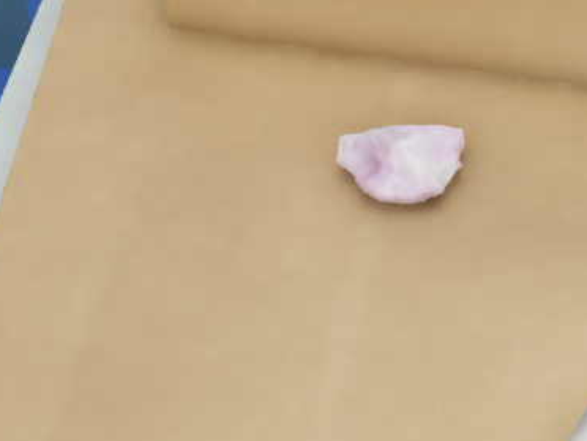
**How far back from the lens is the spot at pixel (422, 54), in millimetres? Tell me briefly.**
The spot at pixel (422, 54) has a depth from the camera of 845 millimeters.

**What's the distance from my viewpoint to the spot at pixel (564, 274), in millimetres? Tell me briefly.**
From the lens, the spot at pixel (564, 274) is about 767 millimeters away.

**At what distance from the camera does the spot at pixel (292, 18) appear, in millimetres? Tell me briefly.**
The distance from the camera to the spot at pixel (292, 18) is 853 millimeters.

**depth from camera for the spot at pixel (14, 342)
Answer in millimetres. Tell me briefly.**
In this image, the depth of the spot at pixel (14, 342) is roughly 761 millimeters.

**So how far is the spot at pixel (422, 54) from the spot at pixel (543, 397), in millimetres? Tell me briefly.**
From the spot at pixel (422, 54) to the spot at pixel (543, 397) it is 144 millimeters.

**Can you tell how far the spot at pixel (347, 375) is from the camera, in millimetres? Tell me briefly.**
The spot at pixel (347, 375) lies at roughly 741 millimeters from the camera.

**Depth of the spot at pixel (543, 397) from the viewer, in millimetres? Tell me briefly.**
The camera sees the spot at pixel (543, 397) at a depth of 729 millimeters.

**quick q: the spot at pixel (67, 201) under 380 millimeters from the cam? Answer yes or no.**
no

